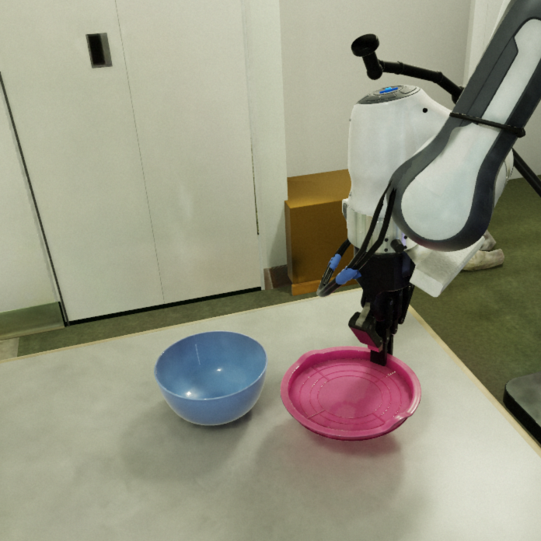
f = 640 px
[request] In the real world, how wide is the blue bowl at 216,389?
[reply] 0.147 m
